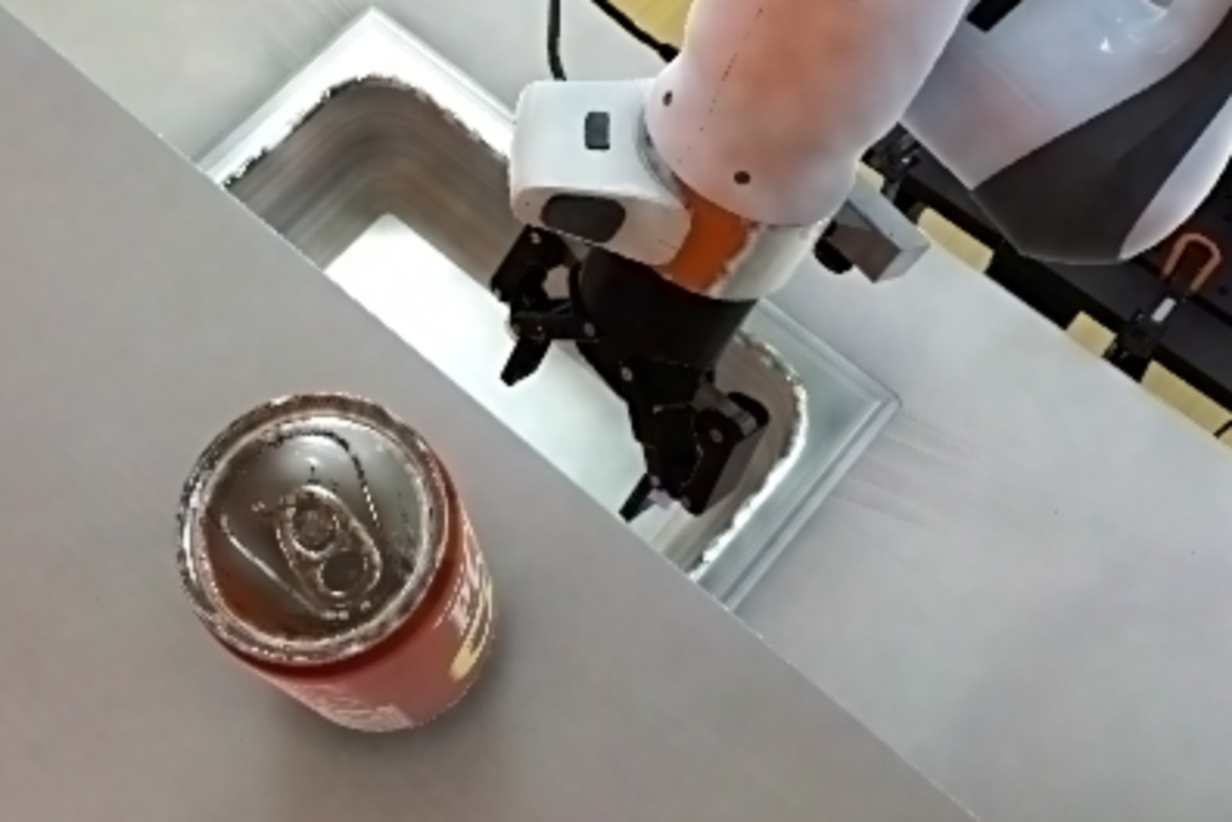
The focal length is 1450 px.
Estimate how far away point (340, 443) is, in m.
0.291
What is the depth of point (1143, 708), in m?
0.858
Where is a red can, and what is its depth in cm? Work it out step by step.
Location: (318, 499)
Endpoints: (241, 662), (441, 462)
Size in the image = √((441 − 241)² + (662 − 462)²) = 283 px
Actual size ≈ 5.4 cm
Depth = focal length × actual size / size in the image = 1450 × 5.4 / 283 = 27.7 cm
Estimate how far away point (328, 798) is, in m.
0.360
